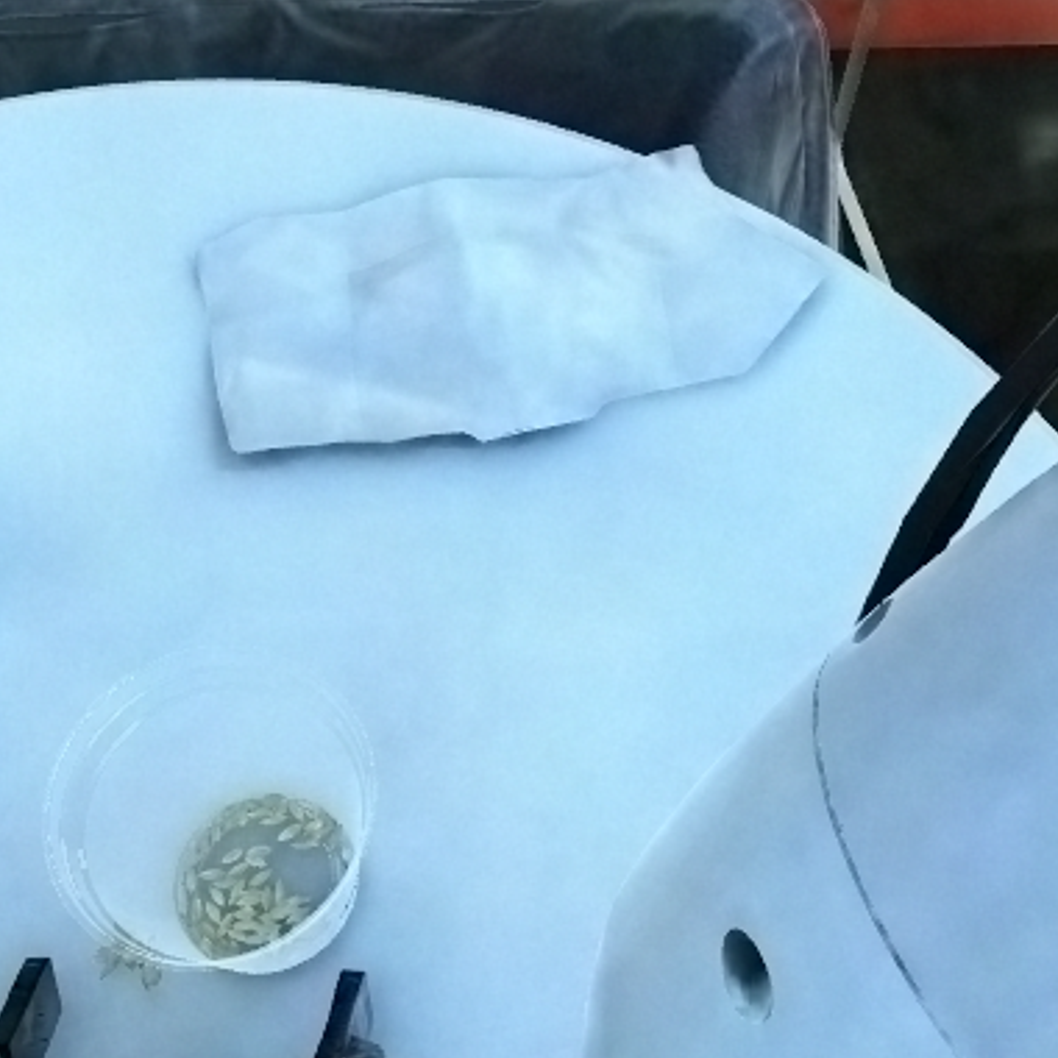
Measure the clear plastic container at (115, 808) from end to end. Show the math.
True size ≈ 9.3 cm
Endpoints: (41, 802), (375, 814)
Size in the image = √((375 − 41)² + (814 − 802)²) = 334 px
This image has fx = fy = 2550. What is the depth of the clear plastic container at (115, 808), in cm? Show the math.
Distance from the camera = focal length × true size ÷ size in the image = 2550 × 9.3 ÷ 334 = 71.0 cm
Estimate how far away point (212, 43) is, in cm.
133.0
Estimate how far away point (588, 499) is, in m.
0.817
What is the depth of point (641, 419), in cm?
82.8
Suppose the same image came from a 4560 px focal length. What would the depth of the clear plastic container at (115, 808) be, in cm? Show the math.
Distance from the camera = focal length × true size ÷ size in the image = 4560 × 9.3 ÷ 334 = 127.0 cm
